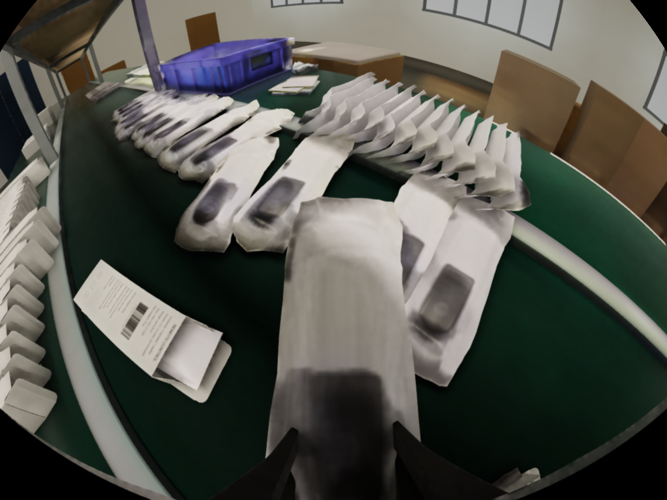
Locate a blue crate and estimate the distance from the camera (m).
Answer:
[249,58], 0.539 m

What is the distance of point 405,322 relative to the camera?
0.145m

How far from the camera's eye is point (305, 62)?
2.721 ft

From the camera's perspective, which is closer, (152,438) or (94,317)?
(152,438)

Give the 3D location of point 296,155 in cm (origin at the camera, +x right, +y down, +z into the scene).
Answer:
(-5.2, -13.1, 35.3)

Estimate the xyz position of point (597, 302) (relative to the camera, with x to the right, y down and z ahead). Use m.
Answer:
(0.332, 0.066, 0.213)

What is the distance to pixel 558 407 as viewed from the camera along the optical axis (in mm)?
157

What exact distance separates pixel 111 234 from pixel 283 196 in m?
0.267

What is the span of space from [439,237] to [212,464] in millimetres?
295

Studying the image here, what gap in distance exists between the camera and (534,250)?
0.255 meters

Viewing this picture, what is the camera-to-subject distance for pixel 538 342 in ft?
0.654

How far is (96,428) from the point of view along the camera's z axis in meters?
0.133

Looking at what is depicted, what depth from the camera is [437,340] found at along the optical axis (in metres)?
0.191

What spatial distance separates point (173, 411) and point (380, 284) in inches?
7.88

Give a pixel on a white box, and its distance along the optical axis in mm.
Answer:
(102, 290), 203 mm

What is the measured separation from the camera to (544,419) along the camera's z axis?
0.153 metres

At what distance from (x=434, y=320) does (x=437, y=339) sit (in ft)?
0.052

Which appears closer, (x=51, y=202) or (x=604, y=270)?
(x=604, y=270)

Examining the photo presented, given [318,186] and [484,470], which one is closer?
[484,470]
